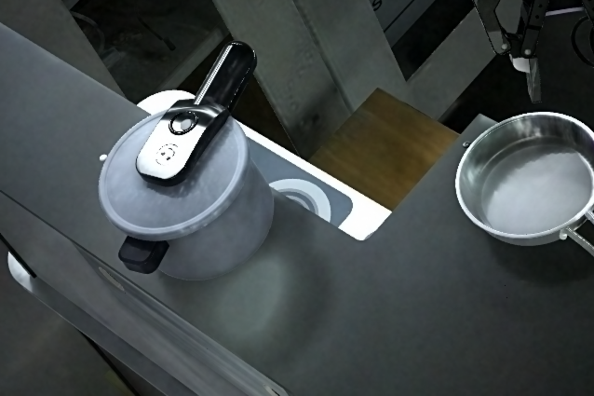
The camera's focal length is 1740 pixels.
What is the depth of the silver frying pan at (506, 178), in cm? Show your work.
Physical span ≈ 9.8 cm
Edges: (549, 243), (593, 131)
Span in the image = √((593 − 549)² + (243 − 131)²) = 120 px
Depth = focal length × physical span / span in the image = 1740 × 9.8 / 120 = 142.1 cm
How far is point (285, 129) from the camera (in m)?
2.770
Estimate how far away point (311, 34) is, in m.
2.718
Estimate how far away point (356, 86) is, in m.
2.854
